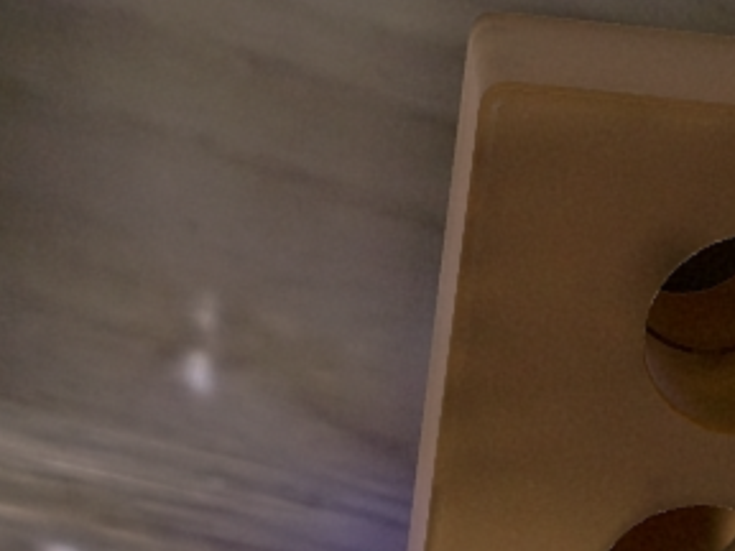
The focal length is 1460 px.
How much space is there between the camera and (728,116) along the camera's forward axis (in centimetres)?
12.9

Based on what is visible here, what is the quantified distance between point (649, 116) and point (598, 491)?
38 mm

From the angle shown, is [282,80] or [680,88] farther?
[282,80]

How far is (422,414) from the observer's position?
18.2 cm

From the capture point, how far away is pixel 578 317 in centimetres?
13.6

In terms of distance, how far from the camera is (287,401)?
0.599 ft

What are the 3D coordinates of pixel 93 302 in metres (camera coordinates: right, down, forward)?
(-0.033, 0.003, 0.179)

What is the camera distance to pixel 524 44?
14.7 centimetres

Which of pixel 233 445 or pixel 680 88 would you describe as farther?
pixel 233 445

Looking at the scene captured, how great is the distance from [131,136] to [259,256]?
0.020 metres

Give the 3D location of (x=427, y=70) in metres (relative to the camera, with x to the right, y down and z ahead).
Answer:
(0.007, -0.023, 0.167)

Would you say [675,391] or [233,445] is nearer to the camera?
[675,391]

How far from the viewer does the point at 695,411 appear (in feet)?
0.465

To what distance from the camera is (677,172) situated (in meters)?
0.131

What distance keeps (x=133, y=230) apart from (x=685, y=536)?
0.248 ft

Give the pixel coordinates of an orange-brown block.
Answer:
(682,524)

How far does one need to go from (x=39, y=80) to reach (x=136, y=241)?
0.071 feet

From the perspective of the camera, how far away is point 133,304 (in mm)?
179
